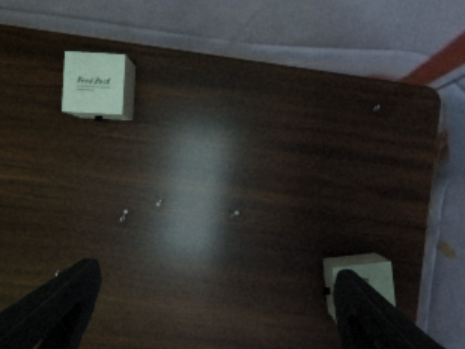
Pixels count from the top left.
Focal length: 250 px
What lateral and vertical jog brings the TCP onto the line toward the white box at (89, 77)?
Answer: left: 17.9 cm / up: 3.2 cm
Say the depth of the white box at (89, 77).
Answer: 31.5 cm
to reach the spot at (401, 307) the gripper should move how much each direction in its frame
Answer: right: 24.8 cm / down: 26.4 cm / forward: 14.4 cm
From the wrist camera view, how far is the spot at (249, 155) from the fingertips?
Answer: 26.5 cm
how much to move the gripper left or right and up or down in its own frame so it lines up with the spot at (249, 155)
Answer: right: 2.8 cm / down: 7.2 cm
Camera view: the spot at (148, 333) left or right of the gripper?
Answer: left
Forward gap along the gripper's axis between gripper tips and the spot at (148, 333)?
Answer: 12.6 cm
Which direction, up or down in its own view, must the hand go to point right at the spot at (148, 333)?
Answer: down
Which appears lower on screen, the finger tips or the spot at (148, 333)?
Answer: the spot at (148, 333)
